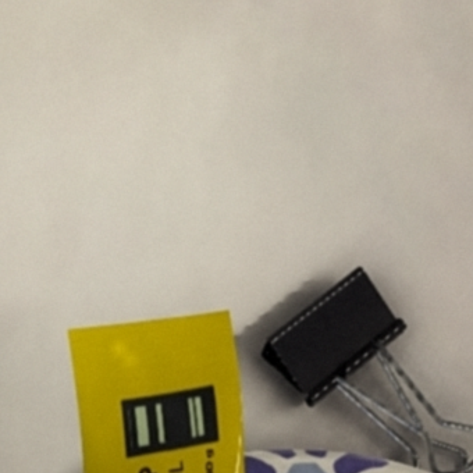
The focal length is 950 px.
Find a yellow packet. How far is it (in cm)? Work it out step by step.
Pixel: (185, 405)
Edge pixels: (79, 422), (241, 407)
Size in the image = √((241 − 79)² + (422 − 407)²) = 163 px
Real size ≈ 2.8 cm
Distance from the camera = focal length × real size / size in the image = 950 × 2.8 / 163 = 16.3 cm
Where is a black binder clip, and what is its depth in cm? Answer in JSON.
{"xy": [358, 316], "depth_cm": 24.5}
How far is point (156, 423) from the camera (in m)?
0.164
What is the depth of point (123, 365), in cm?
17.0
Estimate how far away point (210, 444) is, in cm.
16.2
